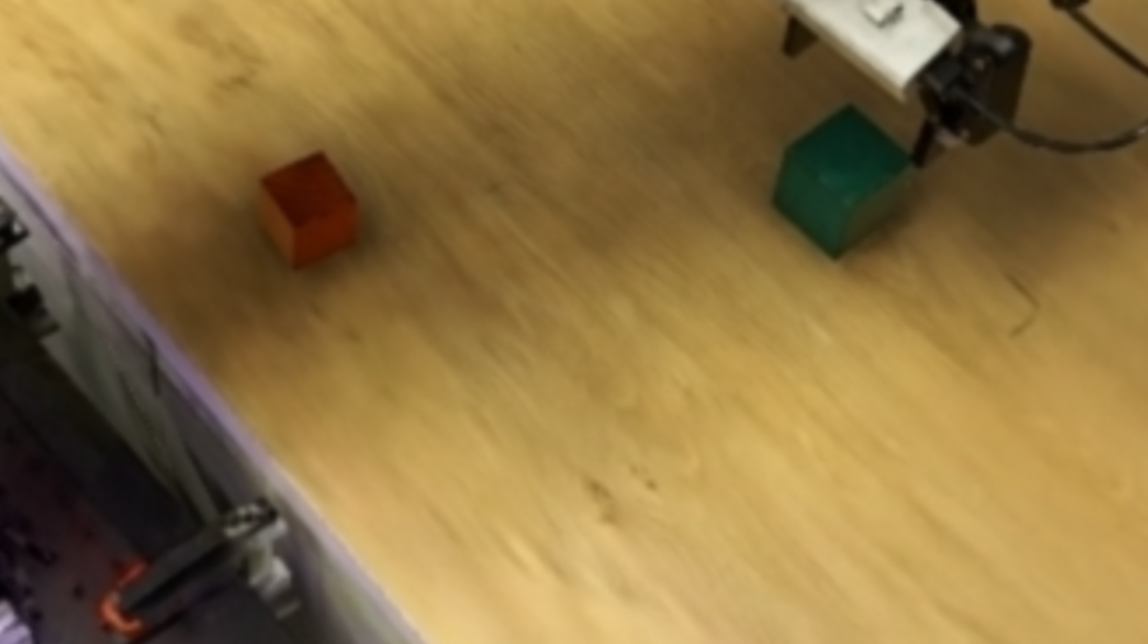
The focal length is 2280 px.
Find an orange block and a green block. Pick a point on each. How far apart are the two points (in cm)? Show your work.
Orange block: pixel (313, 218), depth ~ 119.1 cm
Green block: pixel (845, 201), depth ~ 119.2 cm
Gap in the image plane ~ 27.9 cm
Depth gap = 119.2 - 119.1 = 0.1 cm
Distance = sqrt(gap in the image plane**2 + depth gap**2) = sqrt(27.9**2 + 0.1**2) = 27.9 cm
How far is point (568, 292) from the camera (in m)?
1.22
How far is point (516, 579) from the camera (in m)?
1.12
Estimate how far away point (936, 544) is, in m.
1.14
